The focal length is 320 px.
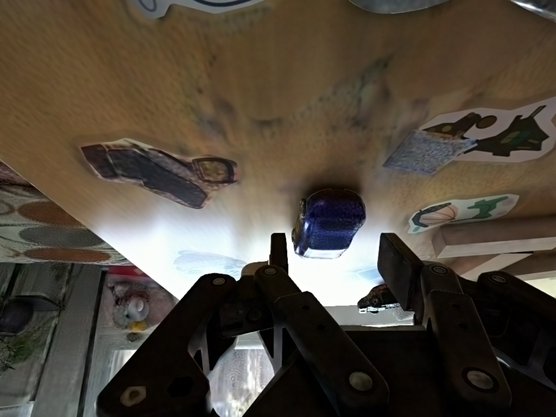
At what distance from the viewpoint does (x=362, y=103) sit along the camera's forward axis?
12.1cm

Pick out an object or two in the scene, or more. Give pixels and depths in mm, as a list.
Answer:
- wooden block [484,233]: 210 mm

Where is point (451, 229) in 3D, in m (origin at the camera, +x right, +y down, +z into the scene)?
(0.115, 0.014, 0.214)

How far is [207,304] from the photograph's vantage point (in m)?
0.101

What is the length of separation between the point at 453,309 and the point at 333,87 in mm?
81

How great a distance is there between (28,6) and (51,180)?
0.093 metres

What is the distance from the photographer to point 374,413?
2.49 inches

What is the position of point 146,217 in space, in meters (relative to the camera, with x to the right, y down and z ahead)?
(-0.079, 0.005, 0.195)

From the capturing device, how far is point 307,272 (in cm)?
29.9

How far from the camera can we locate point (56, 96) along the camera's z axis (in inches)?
4.51

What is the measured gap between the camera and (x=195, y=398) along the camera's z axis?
0.069 metres

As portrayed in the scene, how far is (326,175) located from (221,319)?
0.283 ft

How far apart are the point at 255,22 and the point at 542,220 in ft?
0.720

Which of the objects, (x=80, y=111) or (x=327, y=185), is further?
(x=327, y=185)

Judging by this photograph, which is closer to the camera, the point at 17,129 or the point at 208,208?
the point at 17,129

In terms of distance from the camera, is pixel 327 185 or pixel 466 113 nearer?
pixel 466 113

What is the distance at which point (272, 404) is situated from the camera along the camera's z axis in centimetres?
7.0

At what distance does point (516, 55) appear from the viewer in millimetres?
105
